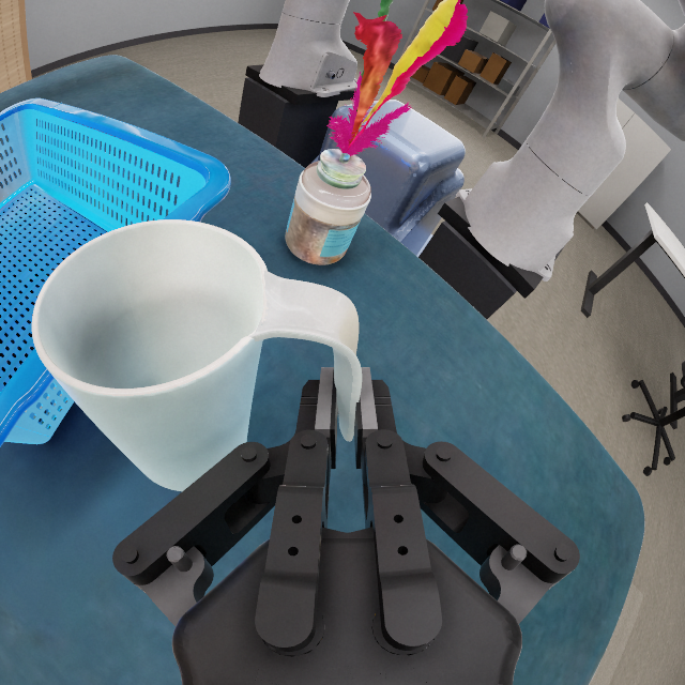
the blue basket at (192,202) left/right of gripper - Left.
lateral gap from the fingertips to the colorful feather toy - Right 2.0 in.
the clear jar at (302,232) side relative to gripper (left/right) - Left.
